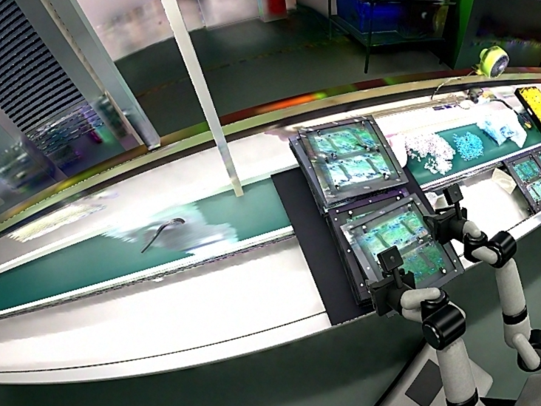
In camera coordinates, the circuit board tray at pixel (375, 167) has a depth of 79.6 cm.
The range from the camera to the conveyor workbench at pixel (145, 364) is 67.8 cm.
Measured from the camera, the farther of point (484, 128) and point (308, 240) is point (484, 128).
